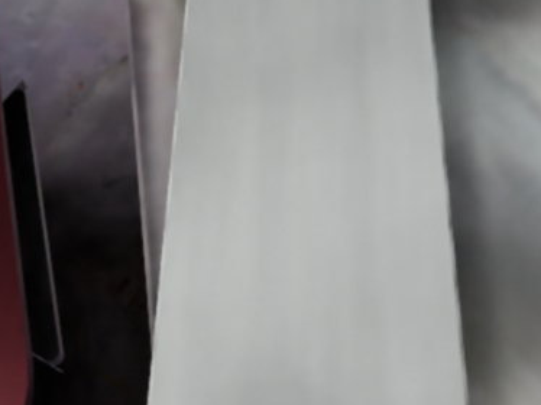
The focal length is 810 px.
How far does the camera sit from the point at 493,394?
126 mm

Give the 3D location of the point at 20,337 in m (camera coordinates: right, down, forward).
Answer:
(-0.130, 0.070, 0.429)

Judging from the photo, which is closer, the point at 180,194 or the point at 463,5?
the point at 180,194

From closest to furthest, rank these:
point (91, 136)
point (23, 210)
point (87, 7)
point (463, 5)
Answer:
point (463, 5) → point (23, 210) → point (91, 136) → point (87, 7)

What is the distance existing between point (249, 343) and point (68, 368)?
0.587 m

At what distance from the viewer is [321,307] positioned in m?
0.121

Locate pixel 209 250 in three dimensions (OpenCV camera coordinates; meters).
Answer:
(-0.009, 0.007, 0.126)

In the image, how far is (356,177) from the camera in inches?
5.13

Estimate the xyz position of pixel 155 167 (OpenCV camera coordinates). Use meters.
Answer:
(-0.021, -0.006, 0.148)

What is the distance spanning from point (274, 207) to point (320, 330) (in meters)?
0.021

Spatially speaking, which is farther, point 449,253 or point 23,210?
point 23,210

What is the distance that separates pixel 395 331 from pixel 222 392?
26 millimetres

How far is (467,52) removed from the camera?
156 millimetres

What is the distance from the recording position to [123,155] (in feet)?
2.501

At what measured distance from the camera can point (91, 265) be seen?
28.04 inches

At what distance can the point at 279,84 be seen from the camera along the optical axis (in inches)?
5.50

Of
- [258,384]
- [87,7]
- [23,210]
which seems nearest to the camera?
[258,384]

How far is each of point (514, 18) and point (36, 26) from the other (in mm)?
754

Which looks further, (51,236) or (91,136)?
(91,136)

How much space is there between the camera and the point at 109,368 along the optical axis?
0.669 meters

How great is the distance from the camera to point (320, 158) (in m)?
0.132

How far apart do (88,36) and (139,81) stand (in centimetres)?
70.8

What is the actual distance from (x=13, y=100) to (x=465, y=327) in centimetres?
51.5
